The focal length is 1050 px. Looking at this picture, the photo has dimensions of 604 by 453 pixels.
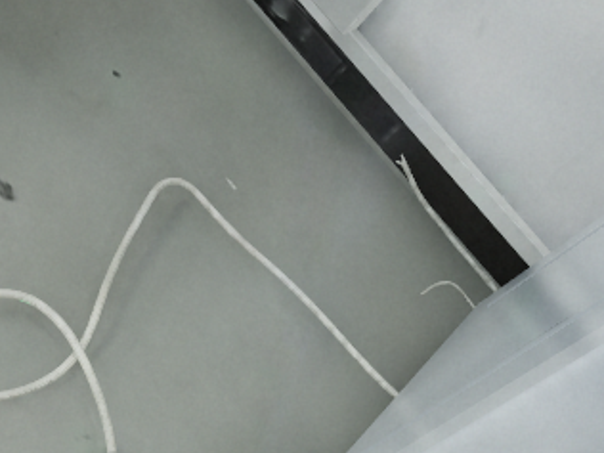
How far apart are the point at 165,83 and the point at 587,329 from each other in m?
0.576

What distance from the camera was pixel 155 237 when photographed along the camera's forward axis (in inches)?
37.20

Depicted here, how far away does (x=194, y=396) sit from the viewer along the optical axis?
870 mm

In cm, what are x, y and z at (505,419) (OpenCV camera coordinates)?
(12.0, 11.4, 61.7)

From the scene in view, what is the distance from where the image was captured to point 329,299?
1.036 meters

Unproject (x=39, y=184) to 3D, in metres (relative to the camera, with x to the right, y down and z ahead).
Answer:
(-0.227, -0.036, 0.900)

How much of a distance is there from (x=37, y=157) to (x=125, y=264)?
12.2 cm

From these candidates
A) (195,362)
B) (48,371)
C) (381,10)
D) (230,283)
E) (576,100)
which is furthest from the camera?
(381,10)

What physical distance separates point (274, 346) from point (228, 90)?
30.9 centimetres

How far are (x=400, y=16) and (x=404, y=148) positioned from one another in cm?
14.6

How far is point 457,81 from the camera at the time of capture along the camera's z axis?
3.797 ft

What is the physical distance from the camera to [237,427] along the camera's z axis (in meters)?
0.880

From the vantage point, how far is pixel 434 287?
1.145 m

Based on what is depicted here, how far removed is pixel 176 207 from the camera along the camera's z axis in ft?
3.222

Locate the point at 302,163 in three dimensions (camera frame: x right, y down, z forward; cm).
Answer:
(0.1, -6.7, 113.0)

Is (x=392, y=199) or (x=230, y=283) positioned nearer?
(x=230, y=283)

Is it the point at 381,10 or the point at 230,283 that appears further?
the point at 381,10

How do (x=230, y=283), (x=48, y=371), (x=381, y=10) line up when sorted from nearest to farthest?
(x=48, y=371) < (x=230, y=283) < (x=381, y=10)

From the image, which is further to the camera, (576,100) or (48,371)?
(576,100)

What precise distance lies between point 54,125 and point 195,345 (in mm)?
239

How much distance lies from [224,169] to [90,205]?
0.570 ft

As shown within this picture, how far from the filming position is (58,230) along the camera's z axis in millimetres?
884

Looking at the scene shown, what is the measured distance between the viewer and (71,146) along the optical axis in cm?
94.7
